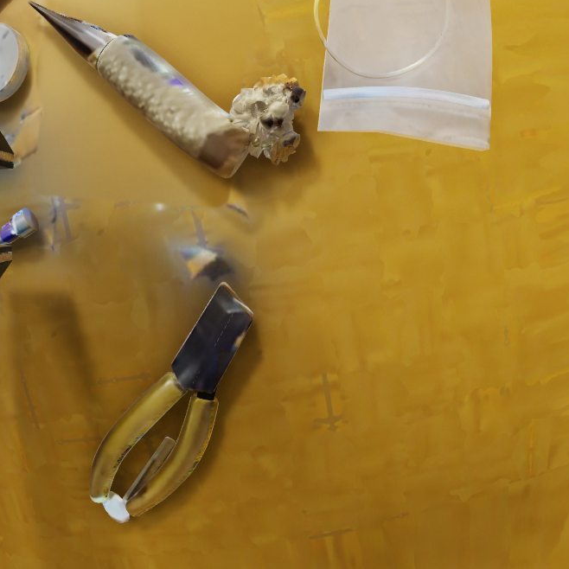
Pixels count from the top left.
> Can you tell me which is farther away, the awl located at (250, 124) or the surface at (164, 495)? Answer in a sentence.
Comparing how far the awl located at (250, 124) and the surface at (164, 495) are from the camera, the farther is the surface at (164, 495).
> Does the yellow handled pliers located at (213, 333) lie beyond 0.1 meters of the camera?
Yes.
